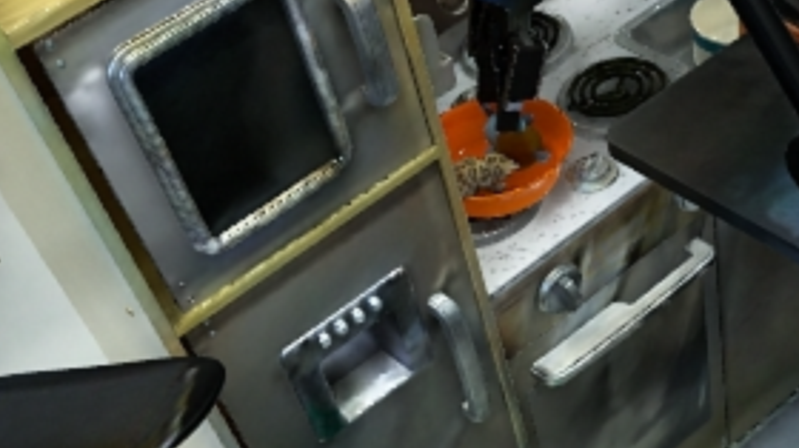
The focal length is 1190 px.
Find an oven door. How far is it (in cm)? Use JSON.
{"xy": [603, 409], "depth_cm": 135.9}
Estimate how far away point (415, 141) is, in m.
0.965
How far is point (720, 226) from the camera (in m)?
1.320
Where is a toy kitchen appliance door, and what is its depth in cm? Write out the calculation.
Position in the image: (186, 78)
Opposite edges: (106, 178), (393, 11)
Span in the image = sqrt((393 - 106)^2 + (178 - 11)^2) = 332 px
Actual span: about 24.6 cm
Depth = focal length * actual span / span in the image = 1190 * 24.6 / 332 = 88.2 cm
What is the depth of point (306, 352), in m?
1.008
